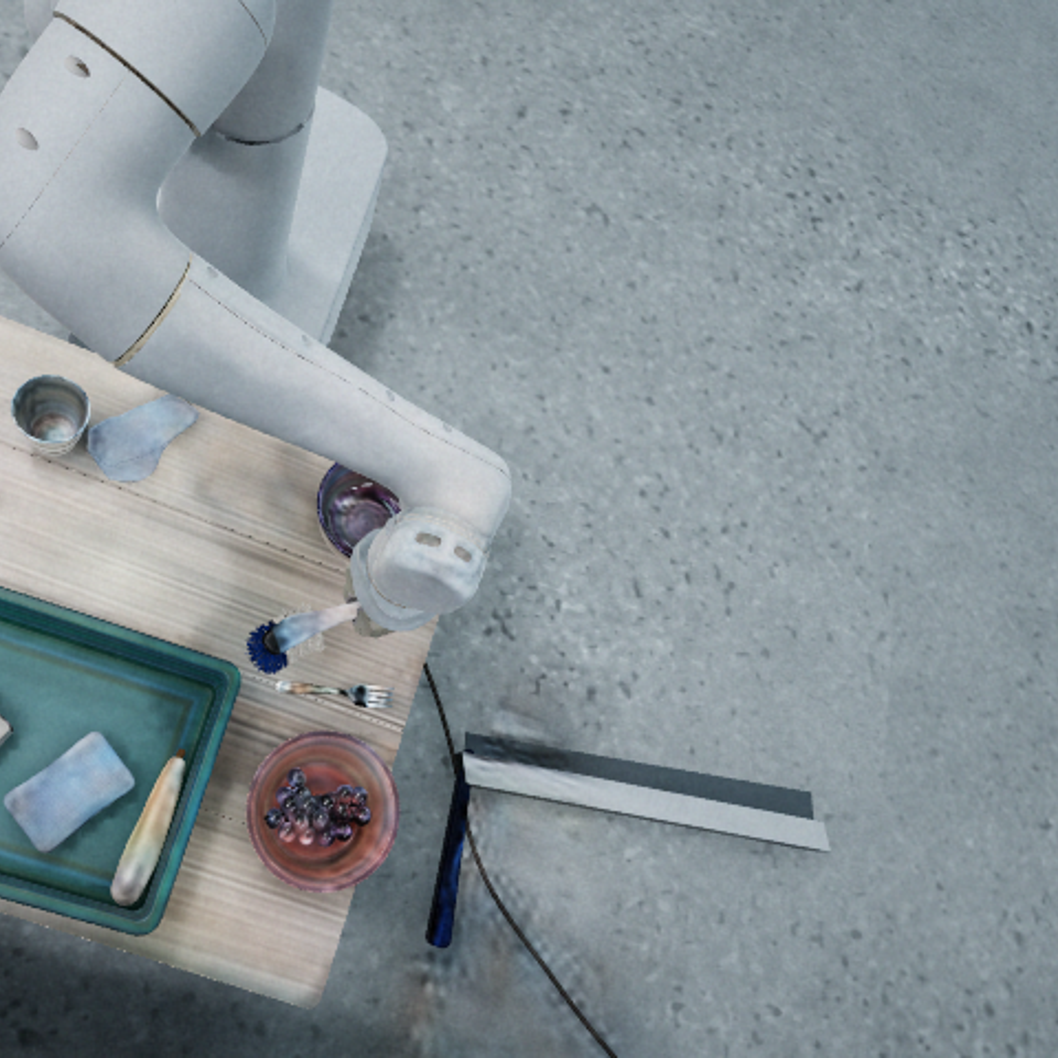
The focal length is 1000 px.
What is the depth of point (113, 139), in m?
0.562
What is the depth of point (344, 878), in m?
1.017
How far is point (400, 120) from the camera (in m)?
1.963
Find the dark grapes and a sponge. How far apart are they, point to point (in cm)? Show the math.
Dark grapes: at (300, 816), depth ≈ 102.1 cm
Sponge: at (93, 761), depth ≈ 99.8 cm
Gap in the image plane ≈ 21.3 cm
Depth gap = 102.1 − 99.8 = 2.3 cm
Distance = √(gap in the image plane² + depth gap²) = √(21.3² + 2.3²) = 21.4 cm
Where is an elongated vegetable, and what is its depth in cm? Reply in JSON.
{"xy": [162, 810], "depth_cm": 99.9}
